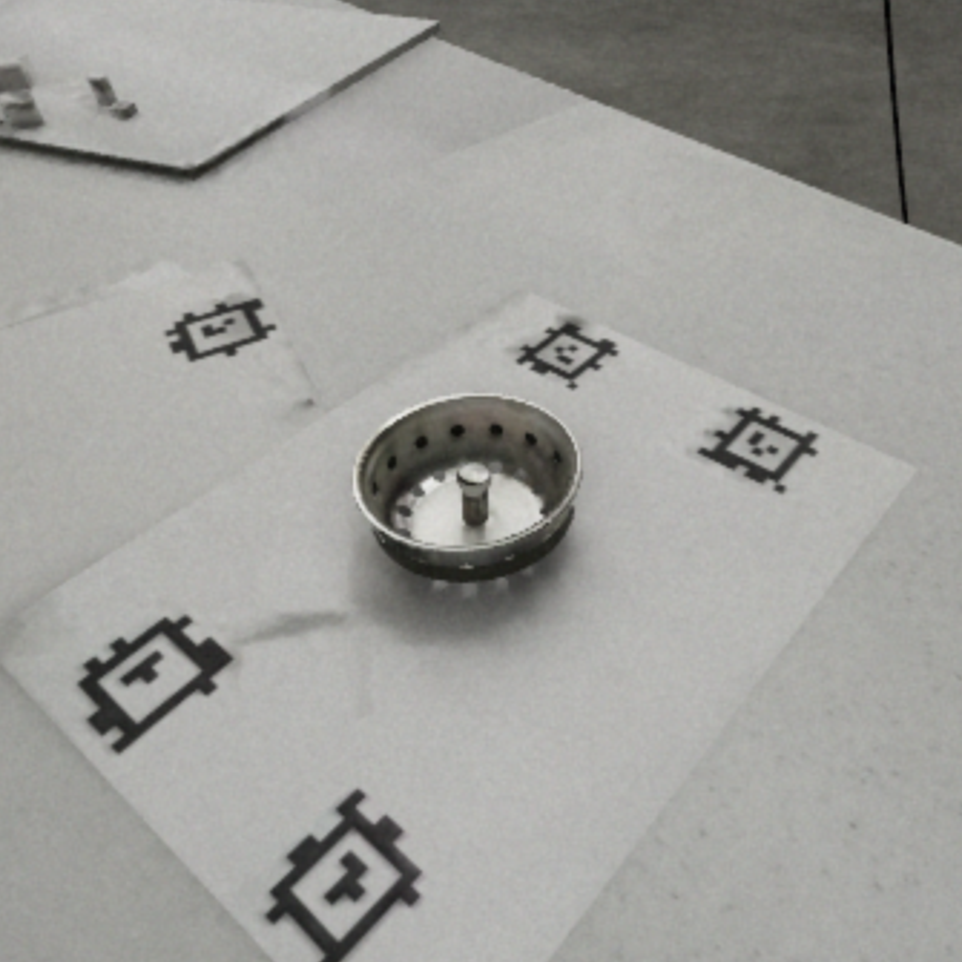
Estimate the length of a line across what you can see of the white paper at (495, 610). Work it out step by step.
Real size ~ 27.3 cm
Edges: (201, 882), (738, 387)
Size in the image = sqrt((738 - 201)**2 + (882 - 387)**2) = 730 px
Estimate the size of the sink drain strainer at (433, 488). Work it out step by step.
Real size ~ 7.8 cm
Edges: (353, 488), (579, 488)
Size in the image = 579 - 353 = 226 px
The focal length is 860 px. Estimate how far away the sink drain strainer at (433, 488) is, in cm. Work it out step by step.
Distance from the camera = focal length * real size / size in the image = 860 * 7.8 / 226 = 29.7 cm
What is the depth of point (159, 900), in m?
0.237
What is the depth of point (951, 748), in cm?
25.9
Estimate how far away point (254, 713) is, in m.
0.274
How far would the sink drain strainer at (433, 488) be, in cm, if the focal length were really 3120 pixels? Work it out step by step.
Distance from the camera = focal length * real size / size in the image = 3120 * 7.8 / 226 = 107.7 cm
